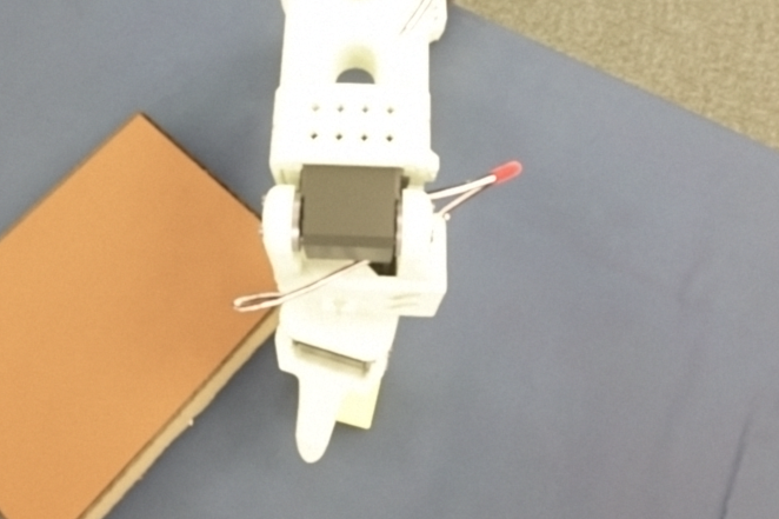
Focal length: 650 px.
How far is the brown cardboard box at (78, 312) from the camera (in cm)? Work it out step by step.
Physical size ≈ 16.8 cm
Edge pixels: (5, 231), (184, 428)
Apparent size = √((184 − 5)² + (428 − 231)²) = 266 px
Depth = focal length × physical size ÷ apparent size = 650 × 16.8 ÷ 266 = 41.1 cm
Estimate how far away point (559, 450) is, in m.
0.400
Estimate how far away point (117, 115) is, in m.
0.485
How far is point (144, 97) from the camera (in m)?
0.490
